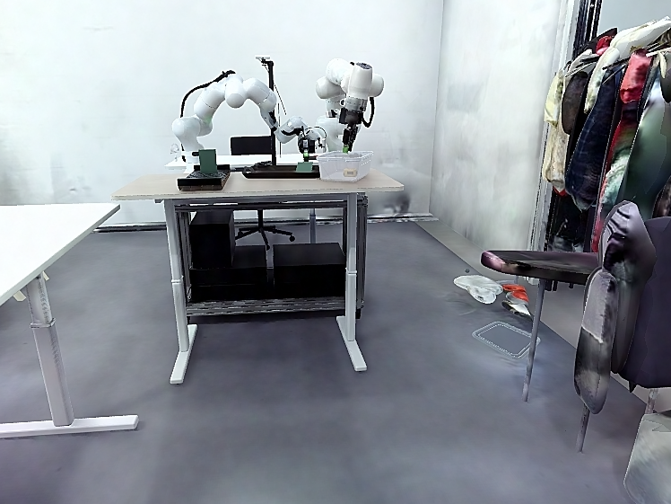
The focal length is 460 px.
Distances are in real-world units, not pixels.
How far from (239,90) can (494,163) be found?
7.628 feet

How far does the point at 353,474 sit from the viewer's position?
5.247ft

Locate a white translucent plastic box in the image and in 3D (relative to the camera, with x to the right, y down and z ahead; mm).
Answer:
(328, 163), at (-34, -393, 2042)

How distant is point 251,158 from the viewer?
3366 mm

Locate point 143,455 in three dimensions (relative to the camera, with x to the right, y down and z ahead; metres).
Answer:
(-0.711, 0.751, 1.650)

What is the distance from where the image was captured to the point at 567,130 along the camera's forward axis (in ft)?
8.356

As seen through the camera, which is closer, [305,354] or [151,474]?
[151,474]

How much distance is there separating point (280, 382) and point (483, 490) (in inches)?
37.43

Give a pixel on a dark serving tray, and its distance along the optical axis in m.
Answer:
[283, 169], 2.402 m

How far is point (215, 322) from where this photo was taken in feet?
8.851

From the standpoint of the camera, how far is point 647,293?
59.39 inches

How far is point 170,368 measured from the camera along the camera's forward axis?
220.8 cm

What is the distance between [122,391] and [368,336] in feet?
4.174

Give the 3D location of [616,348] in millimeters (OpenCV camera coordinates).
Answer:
(889, 305, 1526)

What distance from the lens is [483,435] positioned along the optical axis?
1813 millimetres

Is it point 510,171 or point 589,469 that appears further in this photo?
point 510,171

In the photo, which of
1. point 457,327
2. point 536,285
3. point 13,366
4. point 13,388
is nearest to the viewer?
point 13,388

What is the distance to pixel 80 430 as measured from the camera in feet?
5.708

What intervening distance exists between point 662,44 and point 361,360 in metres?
1.909

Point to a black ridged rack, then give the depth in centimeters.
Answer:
(222,181), 188.9 centimeters
